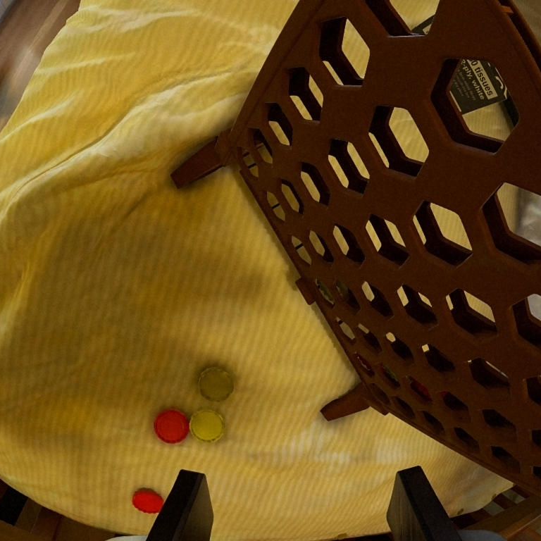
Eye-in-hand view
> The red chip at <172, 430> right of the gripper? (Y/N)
N
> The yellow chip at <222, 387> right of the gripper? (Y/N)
N
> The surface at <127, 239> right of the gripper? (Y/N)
N
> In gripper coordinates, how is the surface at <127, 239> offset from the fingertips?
left 13.0 cm; up 7.2 cm; forward 15.2 cm
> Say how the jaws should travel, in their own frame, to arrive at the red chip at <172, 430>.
left 10.8 cm; down 9.3 cm; forward 15.5 cm
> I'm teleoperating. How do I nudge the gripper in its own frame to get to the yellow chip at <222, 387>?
left 6.4 cm; down 5.8 cm; forward 18.1 cm
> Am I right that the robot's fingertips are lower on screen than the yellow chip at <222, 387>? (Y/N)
Y
